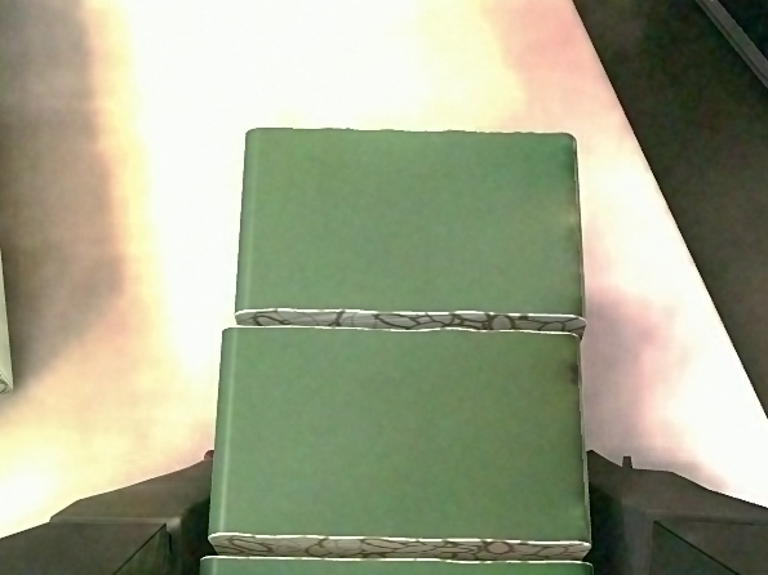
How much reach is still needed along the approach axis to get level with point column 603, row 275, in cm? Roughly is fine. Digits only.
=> 3
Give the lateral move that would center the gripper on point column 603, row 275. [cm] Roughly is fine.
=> right: 3
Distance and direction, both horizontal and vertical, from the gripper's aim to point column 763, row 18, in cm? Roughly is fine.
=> right: 5; up: 4
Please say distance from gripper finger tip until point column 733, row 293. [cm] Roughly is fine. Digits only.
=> 6
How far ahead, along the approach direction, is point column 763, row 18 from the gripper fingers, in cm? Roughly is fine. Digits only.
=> 5
